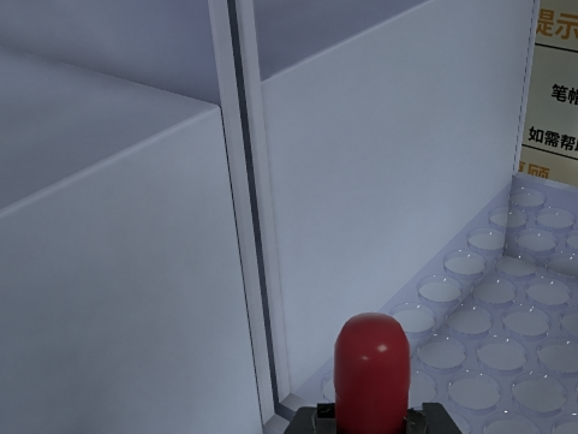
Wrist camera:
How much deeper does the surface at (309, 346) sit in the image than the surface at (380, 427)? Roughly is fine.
around 10cm

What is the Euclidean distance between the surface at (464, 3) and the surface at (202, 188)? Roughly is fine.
around 11cm

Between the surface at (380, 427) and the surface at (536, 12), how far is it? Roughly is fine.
around 20cm

